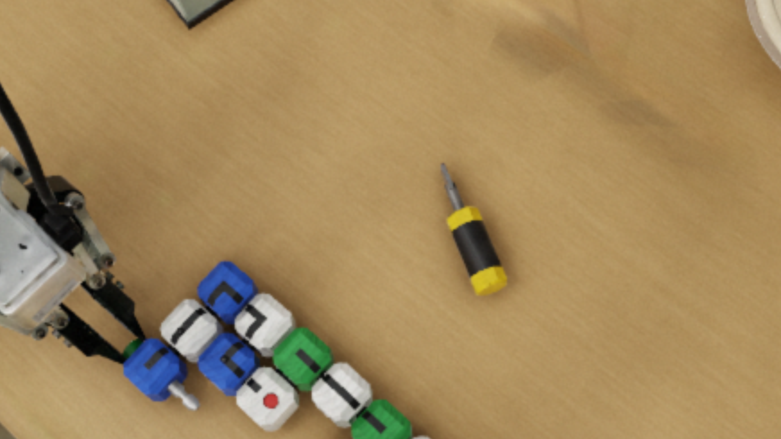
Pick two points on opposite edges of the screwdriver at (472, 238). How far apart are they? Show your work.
True size ≈ 8.8 cm
Opposite edges: (442, 163), (493, 291)
Size in pixels = √((493 − 442)² + (291 − 163)²) = 138 px
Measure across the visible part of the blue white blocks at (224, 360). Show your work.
True size ≈ 9.4 cm
Opposite edges: (173, 311), (286, 419)
Size in pixels = √((286 − 173)² + (419 − 311)²) = 156 px
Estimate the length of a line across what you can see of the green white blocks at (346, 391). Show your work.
True size ≈ 3.0 cm
Opposite edges: (325, 413), (361, 377)
Size in pixels = √((361 − 325)² + (413 − 377)²) = 51 px
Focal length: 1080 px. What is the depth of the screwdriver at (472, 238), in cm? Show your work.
Distance from the camera = focal length × true size ÷ size in pixels = 1080 × 8.8 ÷ 138 = 68.9 cm
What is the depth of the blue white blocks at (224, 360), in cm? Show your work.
Distance from the camera = focal length × true size ÷ size in pixels = 1080 × 9.4 ÷ 156 = 65.1 cm
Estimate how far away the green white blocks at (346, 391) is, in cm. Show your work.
Distance from the camera = focal length × true size ÷ size in pixels = 1080 × 3.0 ÷ 51 = 63.5 cm
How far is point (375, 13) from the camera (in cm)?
73.5
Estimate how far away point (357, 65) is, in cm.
72.3
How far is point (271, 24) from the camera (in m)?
0.740
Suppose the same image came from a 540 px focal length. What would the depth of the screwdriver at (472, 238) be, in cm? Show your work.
Distance from the camera = focal length × true size ÷ size in pixels = 540 × 8.8 ÷ 138 = 34.4 cm
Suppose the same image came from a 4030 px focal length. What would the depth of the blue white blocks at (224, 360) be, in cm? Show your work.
Distance from the camera = focal length × true size ÷ size in pixels = 4030 × 9.4 ÷ 156 = 242.8 cm
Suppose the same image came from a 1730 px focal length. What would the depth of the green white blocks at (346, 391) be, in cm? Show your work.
Distance from the camera = focal length × true size ÷ size in pixels = 1730 × 3.0 ÷ 51 = 101.8 cm
